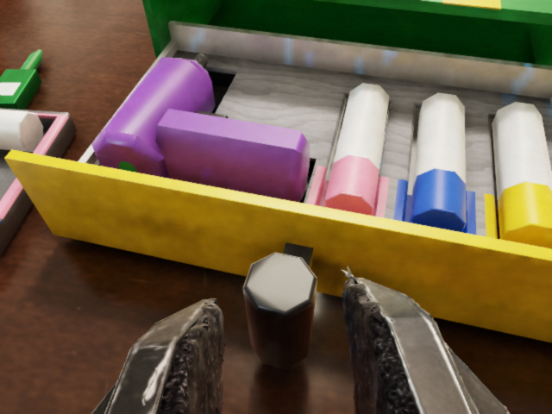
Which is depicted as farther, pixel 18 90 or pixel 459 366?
pixel 18 90

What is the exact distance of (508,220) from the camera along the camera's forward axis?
0.143 metres

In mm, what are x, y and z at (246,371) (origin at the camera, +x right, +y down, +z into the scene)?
(-9, 49, 135)

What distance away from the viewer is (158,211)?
135 millimetres

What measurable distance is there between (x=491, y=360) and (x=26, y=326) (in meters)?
0.144

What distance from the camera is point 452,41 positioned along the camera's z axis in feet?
0.792

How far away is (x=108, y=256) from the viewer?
16.3cm

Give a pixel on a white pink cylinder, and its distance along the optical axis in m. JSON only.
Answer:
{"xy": [358, 122], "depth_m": 0.168}

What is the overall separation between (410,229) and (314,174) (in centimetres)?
5.5

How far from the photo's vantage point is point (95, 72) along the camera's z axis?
0.238 meters

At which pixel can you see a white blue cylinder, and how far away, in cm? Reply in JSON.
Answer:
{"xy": [447, 152], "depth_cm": 15.7}

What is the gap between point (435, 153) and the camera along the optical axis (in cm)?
15.6

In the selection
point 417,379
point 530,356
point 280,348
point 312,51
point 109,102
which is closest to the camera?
point 417,379

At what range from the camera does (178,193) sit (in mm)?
126

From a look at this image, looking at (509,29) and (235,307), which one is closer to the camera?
(235,307)

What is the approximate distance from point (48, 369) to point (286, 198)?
0.294ft

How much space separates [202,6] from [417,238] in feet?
0.624

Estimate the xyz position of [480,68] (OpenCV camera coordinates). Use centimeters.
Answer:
(8.4, -5.7, 18.7)

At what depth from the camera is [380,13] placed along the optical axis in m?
0.262
